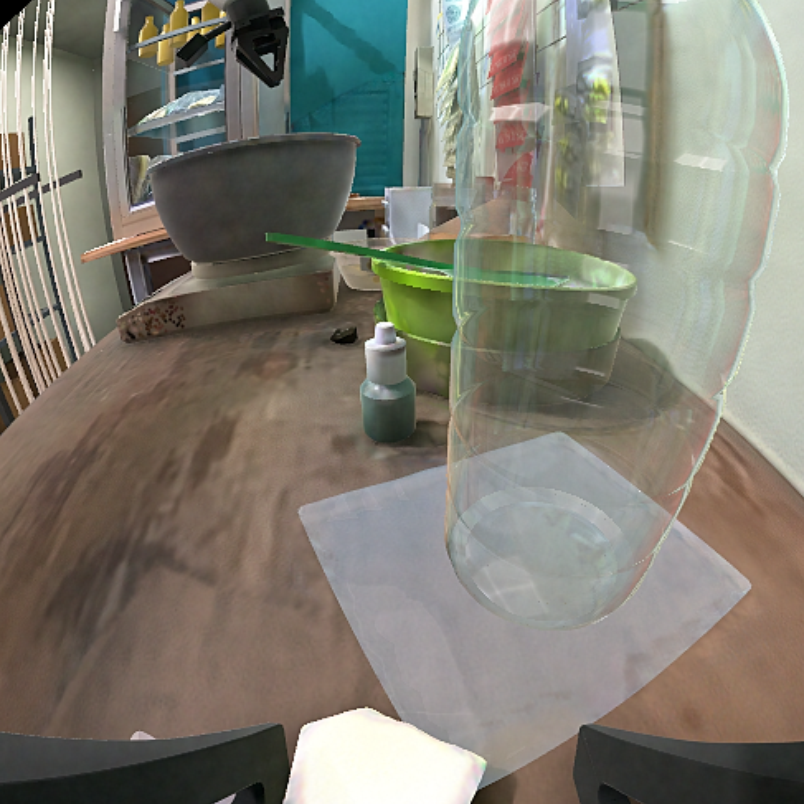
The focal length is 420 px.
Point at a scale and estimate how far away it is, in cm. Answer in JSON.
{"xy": [278, 291], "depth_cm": 31.8}
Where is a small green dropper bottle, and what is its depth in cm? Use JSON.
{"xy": [395, 418], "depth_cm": 17.7}
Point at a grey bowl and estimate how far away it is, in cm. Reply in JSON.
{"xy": [304, 185], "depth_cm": 26.1}
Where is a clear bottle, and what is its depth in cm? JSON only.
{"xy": [611, 86], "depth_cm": 3.6}
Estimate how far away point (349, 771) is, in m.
0.070
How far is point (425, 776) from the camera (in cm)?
6.8
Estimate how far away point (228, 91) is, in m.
0.517
